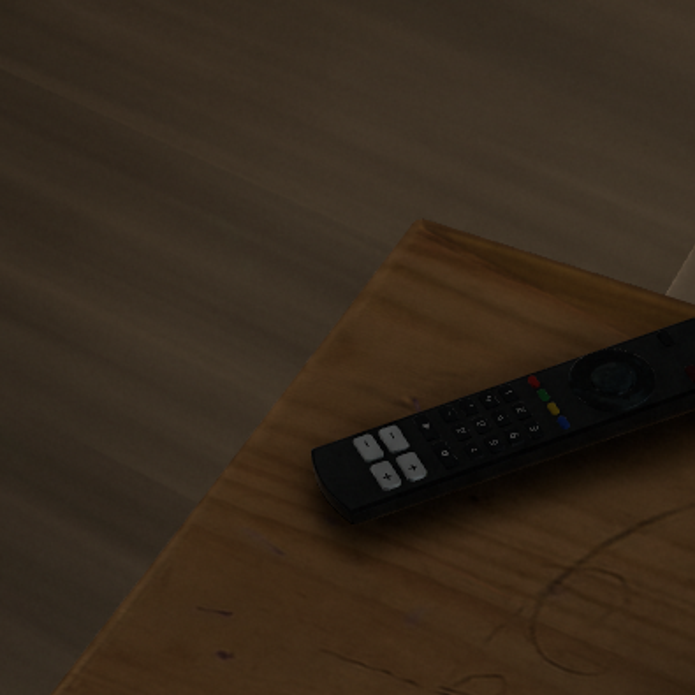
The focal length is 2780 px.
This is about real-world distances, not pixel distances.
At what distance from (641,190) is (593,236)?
83 millimetres

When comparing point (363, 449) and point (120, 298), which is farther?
point (120, 298)

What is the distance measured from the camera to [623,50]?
9.088ft

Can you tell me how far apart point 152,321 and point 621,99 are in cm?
54.7

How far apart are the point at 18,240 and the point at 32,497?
1.101 feet

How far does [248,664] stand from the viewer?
934 mm

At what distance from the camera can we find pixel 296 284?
8.222 ft

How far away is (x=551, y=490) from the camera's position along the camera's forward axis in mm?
993

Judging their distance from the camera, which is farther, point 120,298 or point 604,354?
point 120,298

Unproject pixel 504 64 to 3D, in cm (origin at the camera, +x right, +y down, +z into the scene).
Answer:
(15.5, -28.1, 275.3)

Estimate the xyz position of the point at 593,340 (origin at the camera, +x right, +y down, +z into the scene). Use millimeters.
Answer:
(93, -3, 1052)

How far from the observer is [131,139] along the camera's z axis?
8.745 feet

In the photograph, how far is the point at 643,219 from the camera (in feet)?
8.439

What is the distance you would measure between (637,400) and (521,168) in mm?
1642

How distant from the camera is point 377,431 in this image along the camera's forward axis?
997 millimetres

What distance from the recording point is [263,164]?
2636mm

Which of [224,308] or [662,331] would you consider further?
[224,308]
